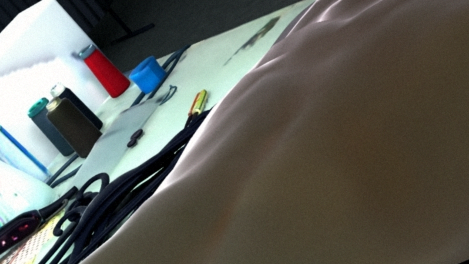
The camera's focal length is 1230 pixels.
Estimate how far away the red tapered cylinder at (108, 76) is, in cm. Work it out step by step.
True size ≈ 10.0 cm
Edge pixels: (82, 50), (123, 92)
Apparent size = √((123 − 82)² + (92 − 50)²) = 59 px
Distance = focal length × true size ÷ apparent size = 1230 × 10.0 ÷ 59 = 208.5 cm
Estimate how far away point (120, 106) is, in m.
2.039
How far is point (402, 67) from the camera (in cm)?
106.0
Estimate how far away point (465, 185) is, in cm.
90.2
